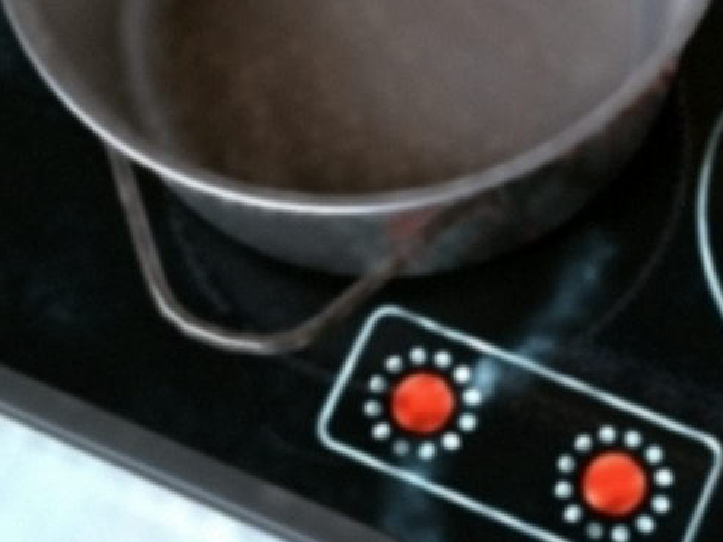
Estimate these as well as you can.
Find the distance between the pot at x=533, y=32 and the camera. Report lengths in cm. Use a full sentence.
Answer: The z-distance from the camera to the pot at x=533, y=32 is 27.4 cm.
Estimate the distance from the camera to point x=450, y=439. Report lengths in cm. Use a full sentence.
Answer: From the lens, point x=450, y=439 is about 25.0 cm away.
Based on this photo, what's the distance between the pot at x=533, y=32 and point x=105, y=72 (cm)? Use a full sentence.
Answer: The pot at x=533, y=32 and point x=105, y=72 sit about 8.1 cm from each other.
Distance of point x=158, y=443 from camera < 40 cm?
Answer: Yes.
camera to point x=154, y=63 distance pls
Report lengths in cm. Use a full sentence.
Answer: The distance between the lens and point x=154, y=63 is 28.2 cm.
